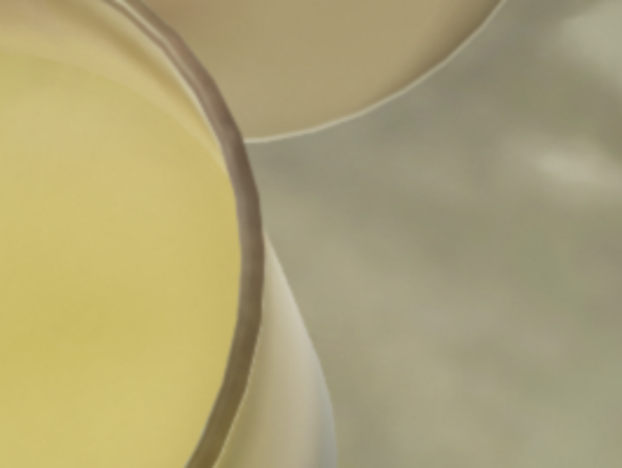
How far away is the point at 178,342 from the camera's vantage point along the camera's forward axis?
39.2 cm

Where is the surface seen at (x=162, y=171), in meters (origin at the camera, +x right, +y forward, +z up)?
(-0.022, 0.405, 0.009)

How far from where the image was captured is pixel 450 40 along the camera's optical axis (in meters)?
0.451

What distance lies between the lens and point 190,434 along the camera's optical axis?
38.6 centimetres

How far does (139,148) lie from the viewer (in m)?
0.407

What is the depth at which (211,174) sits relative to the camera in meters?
0.403

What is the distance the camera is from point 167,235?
0.400 m

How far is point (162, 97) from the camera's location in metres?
0.404

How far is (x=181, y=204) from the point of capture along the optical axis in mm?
402

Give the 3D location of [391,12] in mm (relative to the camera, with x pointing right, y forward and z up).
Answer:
(13, 432, 34)

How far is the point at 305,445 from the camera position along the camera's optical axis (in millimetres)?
400

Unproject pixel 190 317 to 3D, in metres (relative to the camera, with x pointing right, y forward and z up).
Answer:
(-0.017, 0.394, -0.012)
